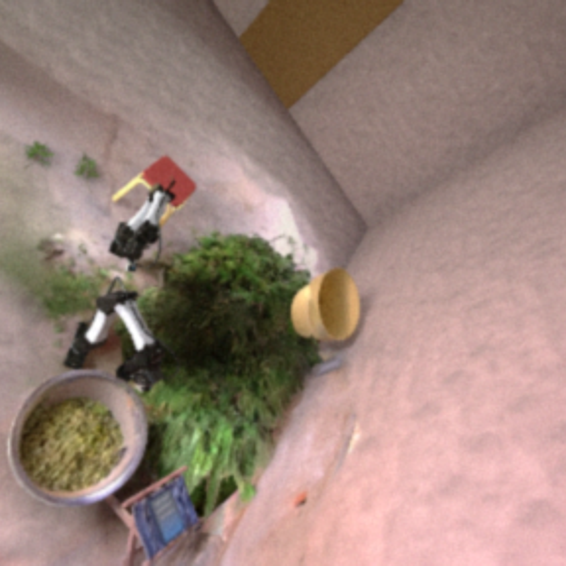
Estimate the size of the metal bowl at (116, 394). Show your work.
True size ≈ 46.2 cm
Edges: (32, 393), (123, 484)
Apparent size = √((123 − 32)² + (484 − 393)²) = 129 px
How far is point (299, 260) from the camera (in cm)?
324.8
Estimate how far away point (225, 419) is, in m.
1.717
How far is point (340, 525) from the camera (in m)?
1.200
